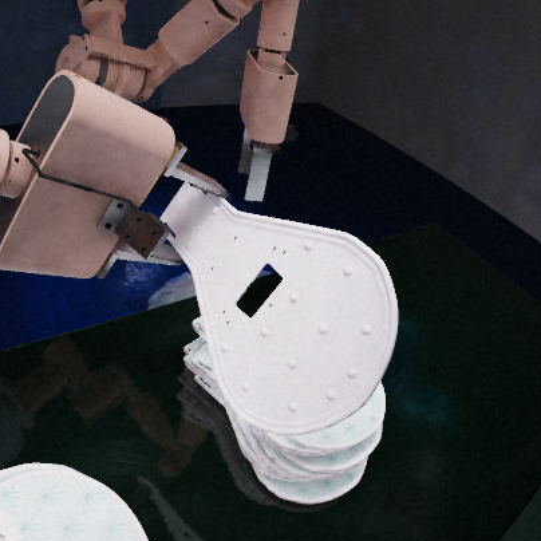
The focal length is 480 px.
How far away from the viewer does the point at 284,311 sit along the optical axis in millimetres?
389

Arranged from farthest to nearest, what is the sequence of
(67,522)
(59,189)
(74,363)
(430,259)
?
(430,259) > (74,363) > (67,522) > (59,189)

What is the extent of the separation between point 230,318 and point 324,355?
0.09 meters

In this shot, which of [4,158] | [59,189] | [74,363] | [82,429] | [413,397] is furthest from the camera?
[413,397]

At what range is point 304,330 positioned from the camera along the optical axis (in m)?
0.38

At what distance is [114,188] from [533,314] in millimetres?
1023

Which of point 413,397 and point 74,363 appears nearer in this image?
point 74,363

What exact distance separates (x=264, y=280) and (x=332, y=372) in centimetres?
53.6

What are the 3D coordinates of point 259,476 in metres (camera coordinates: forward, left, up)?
(0.554, 0.011, -0.254)

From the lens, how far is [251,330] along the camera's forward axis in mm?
403

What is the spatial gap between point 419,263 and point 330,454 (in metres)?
0.63

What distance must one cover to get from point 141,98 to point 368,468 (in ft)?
2.01

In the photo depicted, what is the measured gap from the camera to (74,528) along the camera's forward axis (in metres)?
0.32

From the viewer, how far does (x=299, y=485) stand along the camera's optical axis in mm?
556

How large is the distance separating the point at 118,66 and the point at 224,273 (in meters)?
0.35

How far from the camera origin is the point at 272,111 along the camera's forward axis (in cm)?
58.0

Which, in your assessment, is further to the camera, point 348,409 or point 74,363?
point 74,363

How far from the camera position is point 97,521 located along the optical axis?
33.4 centimetres

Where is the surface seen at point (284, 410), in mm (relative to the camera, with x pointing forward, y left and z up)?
(379, -12, -114)

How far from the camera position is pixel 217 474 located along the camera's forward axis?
0.56 metres

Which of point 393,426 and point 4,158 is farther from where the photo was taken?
point 393,426

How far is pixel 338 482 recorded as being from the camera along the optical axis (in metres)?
0.57

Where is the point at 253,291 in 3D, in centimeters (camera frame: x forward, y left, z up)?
(85.9, 3.0, -3.7)
